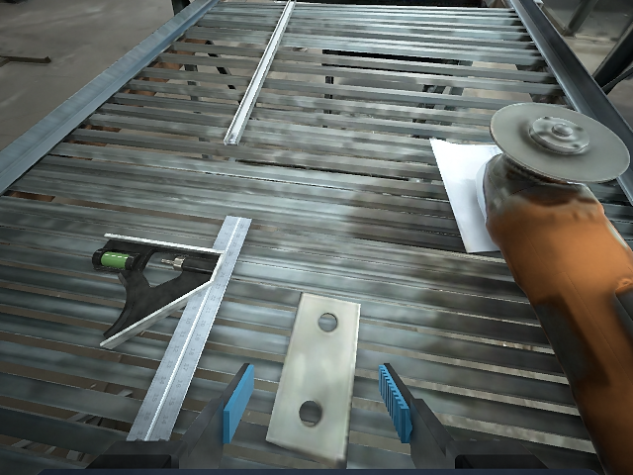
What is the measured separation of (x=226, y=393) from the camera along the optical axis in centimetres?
13.9

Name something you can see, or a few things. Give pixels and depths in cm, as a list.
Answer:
- off-white metal plate [309,358]: 18.9 cm
- metal strip [282,23]: 53.6 cm
- grey steel rail [90,101]: 37.7 cm
- combination square [205,286]: 21.1 cm
- orange angle grinder [586,275]: 16.6 cm

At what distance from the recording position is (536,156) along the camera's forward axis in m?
0.191

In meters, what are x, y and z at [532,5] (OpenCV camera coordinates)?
(0.441, -0.473, 0.546)

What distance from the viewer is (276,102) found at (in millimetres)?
391

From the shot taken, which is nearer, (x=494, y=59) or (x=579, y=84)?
(x=579, y=84)

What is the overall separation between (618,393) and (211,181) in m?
0.344

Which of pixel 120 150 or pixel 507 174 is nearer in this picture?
pixel 507 174

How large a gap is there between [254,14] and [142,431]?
72.3 centimetres

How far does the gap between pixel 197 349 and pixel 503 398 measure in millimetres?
1149

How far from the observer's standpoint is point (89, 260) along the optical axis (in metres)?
0.239

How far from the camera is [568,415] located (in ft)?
0.567

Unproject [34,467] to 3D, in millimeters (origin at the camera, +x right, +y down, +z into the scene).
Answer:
(-169, 137, 160)

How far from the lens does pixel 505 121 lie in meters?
0.215

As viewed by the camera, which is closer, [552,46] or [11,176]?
[11,176]

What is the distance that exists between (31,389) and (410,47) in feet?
2.104

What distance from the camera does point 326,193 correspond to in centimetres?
28.2

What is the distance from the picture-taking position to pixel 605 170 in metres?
0.183
